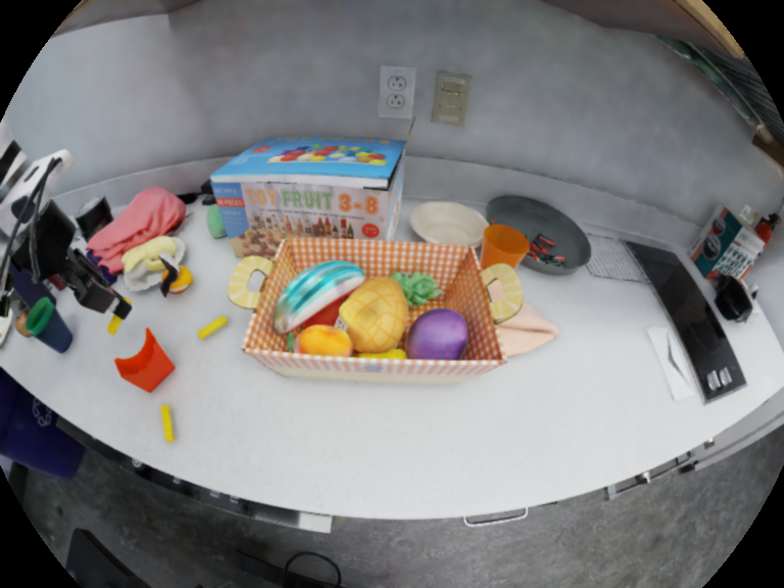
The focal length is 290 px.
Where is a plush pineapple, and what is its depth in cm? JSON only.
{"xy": [376, 332], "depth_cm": 31.8}
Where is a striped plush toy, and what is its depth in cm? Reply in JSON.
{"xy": [299, 296], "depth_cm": 31.7}
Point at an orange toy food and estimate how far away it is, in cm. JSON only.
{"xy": [182, 278], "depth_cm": 41.4}
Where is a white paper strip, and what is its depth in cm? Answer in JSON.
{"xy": [675, 369], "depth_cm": 37.3}
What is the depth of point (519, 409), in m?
0.341
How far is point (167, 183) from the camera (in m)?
0.606
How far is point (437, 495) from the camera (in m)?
0.270
